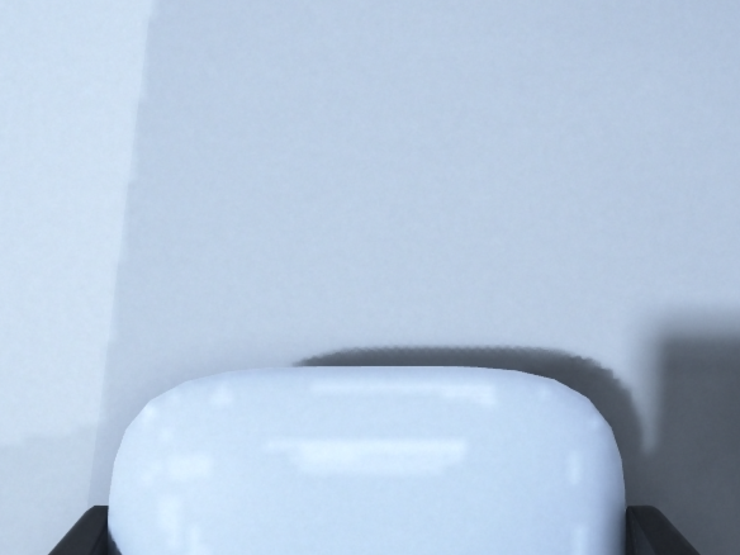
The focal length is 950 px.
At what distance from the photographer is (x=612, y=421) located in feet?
0.49

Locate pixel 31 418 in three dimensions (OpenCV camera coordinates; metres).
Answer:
(-0.052, 0.022, 0.145)

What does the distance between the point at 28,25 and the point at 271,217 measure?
0.161 feet

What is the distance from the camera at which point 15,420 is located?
0.15 meters

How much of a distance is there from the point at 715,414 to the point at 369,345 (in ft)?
0.18

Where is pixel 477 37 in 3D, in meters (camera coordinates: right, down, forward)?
(0.016, -0.037, 0.145)

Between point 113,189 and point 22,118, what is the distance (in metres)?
0.02

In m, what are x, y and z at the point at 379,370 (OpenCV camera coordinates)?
(0.001, 0.010, 0.107)

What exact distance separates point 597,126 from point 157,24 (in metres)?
0.07

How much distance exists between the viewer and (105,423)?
14.2 centimetres

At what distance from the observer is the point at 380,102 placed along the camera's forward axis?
14.4cm

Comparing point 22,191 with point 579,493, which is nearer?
point 579,493

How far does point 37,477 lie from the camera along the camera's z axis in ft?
0.47

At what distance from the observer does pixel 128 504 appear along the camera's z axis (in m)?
0.10

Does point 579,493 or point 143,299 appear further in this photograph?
point 143,299

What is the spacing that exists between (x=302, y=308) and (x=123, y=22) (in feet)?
0.17

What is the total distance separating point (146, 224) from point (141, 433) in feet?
0.16

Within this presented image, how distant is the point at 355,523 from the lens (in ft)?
0.33

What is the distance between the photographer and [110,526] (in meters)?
0.10

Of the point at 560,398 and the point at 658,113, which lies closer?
the point at 560,398

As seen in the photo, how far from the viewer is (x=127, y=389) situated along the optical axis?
0.14 m
